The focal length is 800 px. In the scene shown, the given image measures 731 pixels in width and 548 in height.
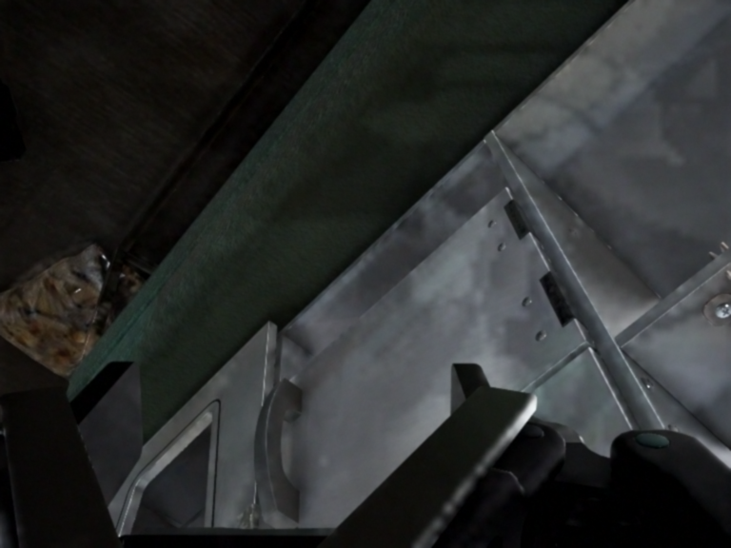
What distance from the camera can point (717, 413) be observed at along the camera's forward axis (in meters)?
0.39

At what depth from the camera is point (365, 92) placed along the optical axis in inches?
25.28

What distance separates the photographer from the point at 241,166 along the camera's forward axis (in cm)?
80.6

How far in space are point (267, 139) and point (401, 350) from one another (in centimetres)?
34.9

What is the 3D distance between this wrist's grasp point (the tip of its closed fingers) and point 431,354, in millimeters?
294

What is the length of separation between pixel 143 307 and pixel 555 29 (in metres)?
0.49

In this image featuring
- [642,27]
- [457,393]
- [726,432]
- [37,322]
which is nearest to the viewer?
[457,393]

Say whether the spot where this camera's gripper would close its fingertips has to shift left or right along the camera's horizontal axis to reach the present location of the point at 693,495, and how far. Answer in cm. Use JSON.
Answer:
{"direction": "right", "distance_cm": 5.8}

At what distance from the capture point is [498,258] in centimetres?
48.0

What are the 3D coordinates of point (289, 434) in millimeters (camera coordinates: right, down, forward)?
(-51, 109, 542)

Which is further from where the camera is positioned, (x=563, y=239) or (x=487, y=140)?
(x=487, y=140)

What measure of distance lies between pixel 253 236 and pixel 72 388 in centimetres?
33.9

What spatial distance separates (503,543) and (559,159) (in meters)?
0.56

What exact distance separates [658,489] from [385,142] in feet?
1.85

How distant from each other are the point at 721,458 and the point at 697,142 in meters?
0.34

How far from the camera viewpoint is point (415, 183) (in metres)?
0.68

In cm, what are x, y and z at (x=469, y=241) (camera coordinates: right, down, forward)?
(6.8, -2.1, 52.1)

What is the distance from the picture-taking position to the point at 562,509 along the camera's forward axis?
0.12m

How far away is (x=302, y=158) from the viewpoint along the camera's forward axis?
67.2cm

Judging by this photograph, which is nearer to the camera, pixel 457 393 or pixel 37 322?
pixel 457 393

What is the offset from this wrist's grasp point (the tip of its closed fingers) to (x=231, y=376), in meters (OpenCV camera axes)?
(-0.101, 0.061, 0.510)

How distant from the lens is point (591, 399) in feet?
1.14

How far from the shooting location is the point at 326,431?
19.93 inches

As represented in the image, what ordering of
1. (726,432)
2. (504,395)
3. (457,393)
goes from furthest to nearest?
(726,432) → (457,393) → (504,395)

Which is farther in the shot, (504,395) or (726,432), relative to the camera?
(726,432)

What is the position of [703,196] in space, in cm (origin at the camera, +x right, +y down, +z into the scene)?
(27.8, -6.4, 65.6)

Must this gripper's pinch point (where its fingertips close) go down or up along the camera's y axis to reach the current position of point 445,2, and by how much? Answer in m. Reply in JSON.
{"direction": "up", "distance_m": 0.234}
